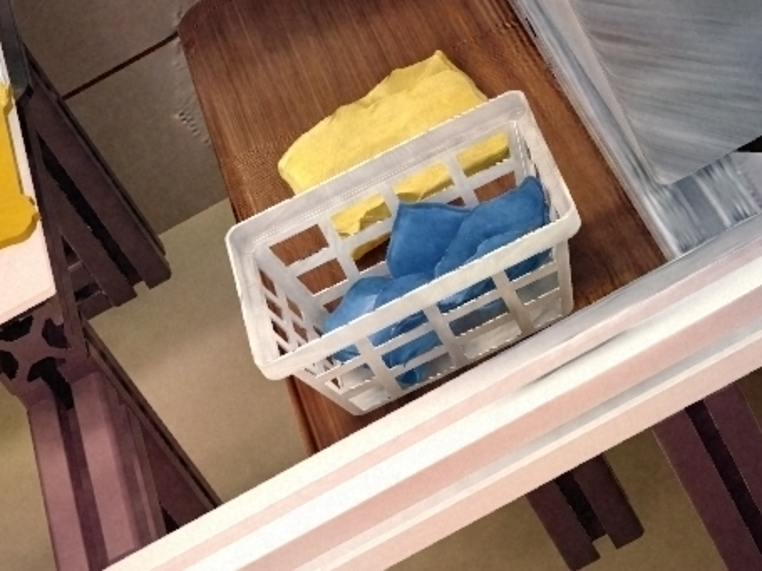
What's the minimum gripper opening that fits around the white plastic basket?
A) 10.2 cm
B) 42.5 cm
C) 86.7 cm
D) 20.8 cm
A)

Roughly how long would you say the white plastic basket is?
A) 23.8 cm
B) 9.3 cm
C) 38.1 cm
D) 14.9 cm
D)

